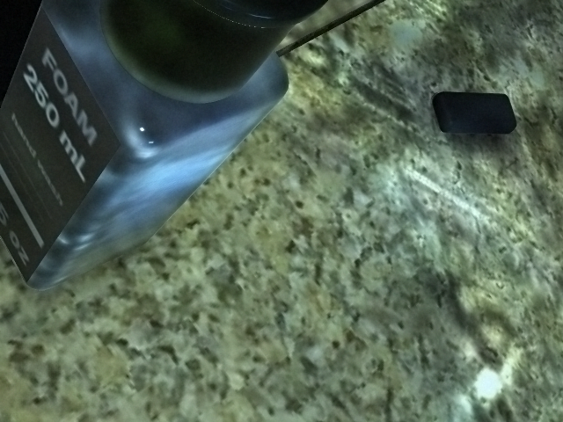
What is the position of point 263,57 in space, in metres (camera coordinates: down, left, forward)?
(-0.036, 0.004, 0.206)

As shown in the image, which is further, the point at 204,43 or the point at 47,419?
the point at 47,419

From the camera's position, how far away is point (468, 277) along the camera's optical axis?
40.2 centimetres

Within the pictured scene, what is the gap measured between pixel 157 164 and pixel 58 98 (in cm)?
3.1

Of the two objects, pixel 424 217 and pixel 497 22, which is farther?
pixel 497 22

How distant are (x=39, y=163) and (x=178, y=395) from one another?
0.11 metres

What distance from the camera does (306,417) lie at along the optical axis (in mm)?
339

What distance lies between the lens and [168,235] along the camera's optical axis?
0.34 metres

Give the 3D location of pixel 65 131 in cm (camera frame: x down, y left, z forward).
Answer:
(-2.1, 5.7, 23.2)

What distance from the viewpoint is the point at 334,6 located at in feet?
1.40

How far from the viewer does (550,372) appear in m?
0.40

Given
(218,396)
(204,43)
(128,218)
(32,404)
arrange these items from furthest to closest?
1. (218,396)
2. (32,404)
3. (128,218)
4. (204,43)

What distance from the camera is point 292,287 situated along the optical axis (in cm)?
35.8

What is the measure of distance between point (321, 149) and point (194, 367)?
11.8 cm

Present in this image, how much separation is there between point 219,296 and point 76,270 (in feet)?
0.20

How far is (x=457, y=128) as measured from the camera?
42.4 centimetres

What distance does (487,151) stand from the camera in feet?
1.44
